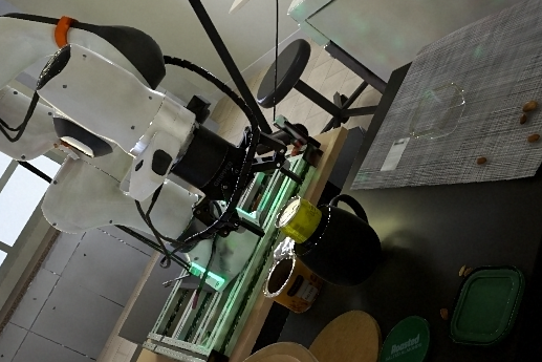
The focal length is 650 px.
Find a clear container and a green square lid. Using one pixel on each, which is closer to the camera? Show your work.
Clear container: pixel (431, 112), depth ≈ 102.6 cm
Green square lid: pixel (494, 299), depth ≈ 71.4 cm
Comparison: 71.4 < 102.6
Closer: green square lid
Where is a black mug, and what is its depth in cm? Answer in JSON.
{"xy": [338, 250], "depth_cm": 89.6}
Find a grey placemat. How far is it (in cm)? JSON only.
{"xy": [493, 50], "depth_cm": 99.5}
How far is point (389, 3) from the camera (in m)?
1.297
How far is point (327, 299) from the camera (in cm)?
101.9
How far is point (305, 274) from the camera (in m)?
1.040
